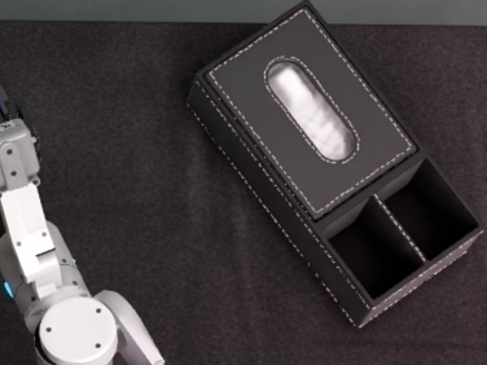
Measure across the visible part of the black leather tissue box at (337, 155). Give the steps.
Actual size ≈ 15.0 cm
Endpoints: (266, 210), (396, 112)
Size in the image = √((396 − 266)² + (210 − 112)²) = 163 px
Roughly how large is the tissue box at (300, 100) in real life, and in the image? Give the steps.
Actual size ≈ 16.4 cm
Endpoints: (254, 40), (365, 184)
Size in the image = √((365 − 254)² + (184 − 40)²) = 182 px
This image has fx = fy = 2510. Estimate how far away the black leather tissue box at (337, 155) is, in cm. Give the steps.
Distance from the camera = focal length × actual size / size in the image = 2510 × 15.0 / 163 = 231.0 cm
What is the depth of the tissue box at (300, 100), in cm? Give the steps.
Distance from the camera = focal length × actual size / size in the image = 2510 × 16.4 / 182 = 226.2 cm
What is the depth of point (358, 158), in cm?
223.4
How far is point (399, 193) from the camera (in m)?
2.319
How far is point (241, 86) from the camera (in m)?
2.252
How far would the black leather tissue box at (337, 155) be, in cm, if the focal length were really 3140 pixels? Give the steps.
Distance from the camera = focal length × actual size / size in the image = 3140 × 15.0 / 163 = 289.0 cm
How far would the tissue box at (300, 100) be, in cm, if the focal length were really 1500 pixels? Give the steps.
Distance from the camera = focal length × actual size / size in the image = 1500 × 16.4 / 182 = 135.2 cm
